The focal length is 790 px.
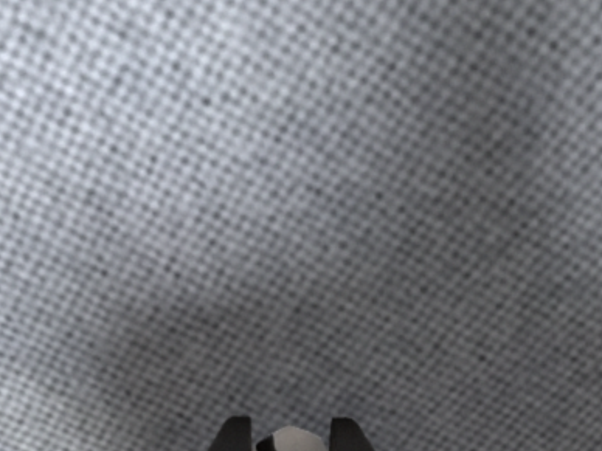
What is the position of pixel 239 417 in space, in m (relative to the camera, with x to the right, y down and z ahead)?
(-0.008, 0.026, 0.104)

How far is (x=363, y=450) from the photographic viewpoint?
9.5 cm

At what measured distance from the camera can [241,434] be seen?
0.099 metres

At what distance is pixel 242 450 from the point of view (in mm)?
94

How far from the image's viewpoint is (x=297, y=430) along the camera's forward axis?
0.105m

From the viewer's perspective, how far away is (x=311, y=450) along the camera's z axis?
104 mm

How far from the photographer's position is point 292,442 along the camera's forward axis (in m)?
0.104

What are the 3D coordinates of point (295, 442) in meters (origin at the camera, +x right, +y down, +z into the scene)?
(-0.001, 0.029, 0.104)

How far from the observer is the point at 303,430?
0.346 ft

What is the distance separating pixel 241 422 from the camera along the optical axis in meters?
0.103

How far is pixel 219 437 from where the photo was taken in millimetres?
98
